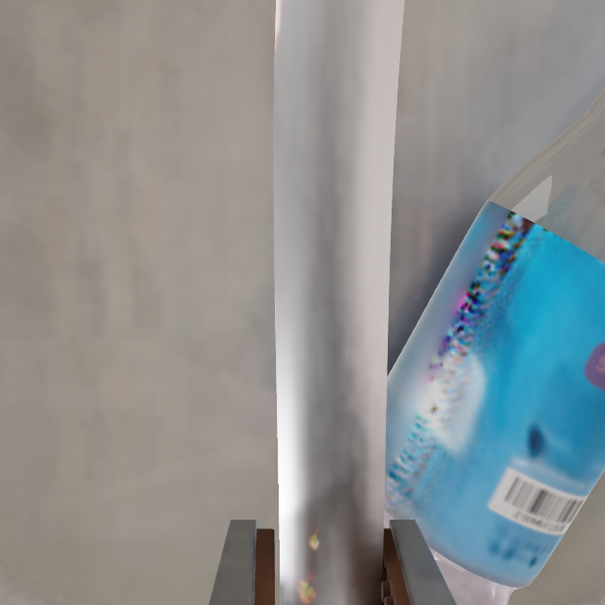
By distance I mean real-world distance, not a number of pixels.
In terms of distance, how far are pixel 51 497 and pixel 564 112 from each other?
0.656ft

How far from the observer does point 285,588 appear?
0.414 ft

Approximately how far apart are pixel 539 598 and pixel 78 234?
0.662 feet

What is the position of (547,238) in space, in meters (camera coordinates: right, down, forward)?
(0.058, -0.015, 0.204)

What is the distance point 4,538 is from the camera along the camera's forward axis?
0.27 metres

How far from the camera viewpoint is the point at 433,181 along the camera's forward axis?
251mm

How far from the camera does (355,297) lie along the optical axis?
0.379ft

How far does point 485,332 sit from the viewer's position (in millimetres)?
207

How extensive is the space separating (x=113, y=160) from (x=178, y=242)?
30 mm

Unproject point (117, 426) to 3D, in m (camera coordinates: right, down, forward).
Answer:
(-0.060, 0.040, 0.265)

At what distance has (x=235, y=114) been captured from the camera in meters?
0.24

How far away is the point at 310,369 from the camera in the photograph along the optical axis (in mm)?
118

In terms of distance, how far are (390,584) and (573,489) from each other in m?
0.11

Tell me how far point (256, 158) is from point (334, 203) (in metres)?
0.14

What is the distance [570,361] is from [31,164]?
0.520 ft

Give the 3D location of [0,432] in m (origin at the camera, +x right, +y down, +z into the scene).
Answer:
(-0.098, 0.042, 0.264)

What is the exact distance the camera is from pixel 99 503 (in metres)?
0.27

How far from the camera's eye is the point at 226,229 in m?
0.25
